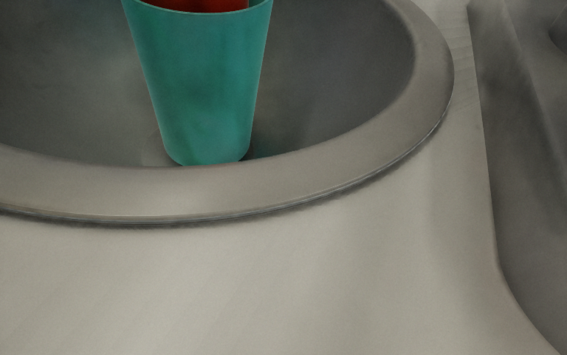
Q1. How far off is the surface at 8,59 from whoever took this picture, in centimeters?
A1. approximately 12.4 cm

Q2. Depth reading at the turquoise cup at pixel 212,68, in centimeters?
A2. approximately 10.9 cm

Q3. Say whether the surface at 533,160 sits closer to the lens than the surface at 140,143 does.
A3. yes

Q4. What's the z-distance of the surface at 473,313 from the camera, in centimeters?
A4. approximately 5.3 cm

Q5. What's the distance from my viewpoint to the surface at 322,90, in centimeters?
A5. approximately 15.7 cm

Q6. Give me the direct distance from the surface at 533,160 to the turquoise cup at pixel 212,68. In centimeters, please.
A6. approximately 8.7 cm

